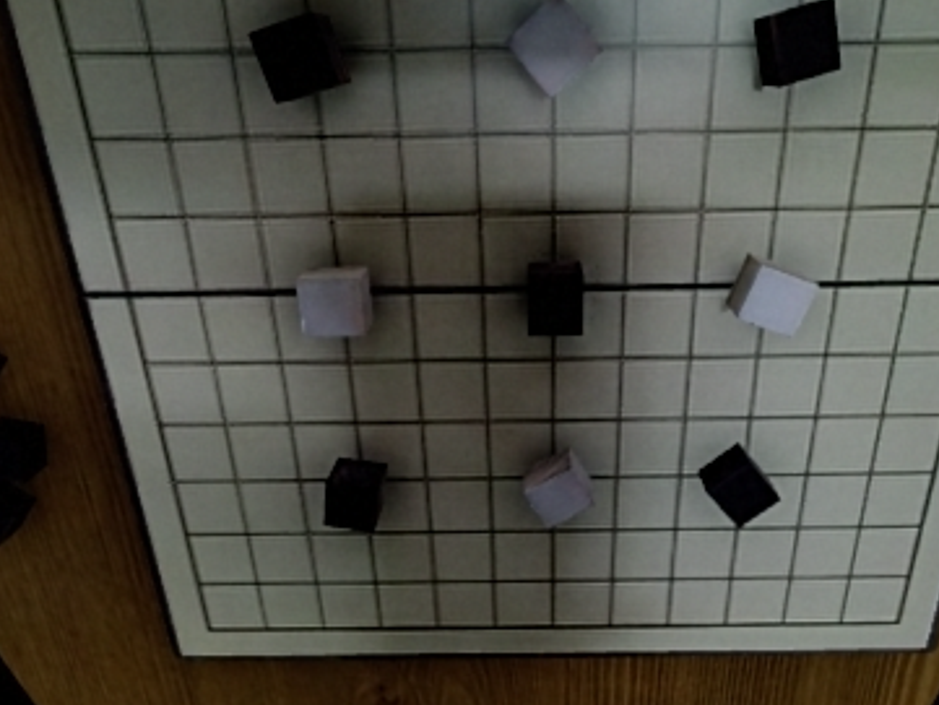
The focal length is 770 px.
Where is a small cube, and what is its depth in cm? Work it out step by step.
Location: (563, 42)
Opposite edges: (530, 18), (579, 72)
Size in pixels = √((579 − 530)² + (72 − 18)²) = 73 px
True size ≈ 1.1 cm
Depth = focal length × true size ÷ size in pixels = 770 × 1.1 ÷ 73 = 11.6 cm
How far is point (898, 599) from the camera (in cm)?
18.4
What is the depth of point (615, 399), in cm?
16.2
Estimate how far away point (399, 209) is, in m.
0.145
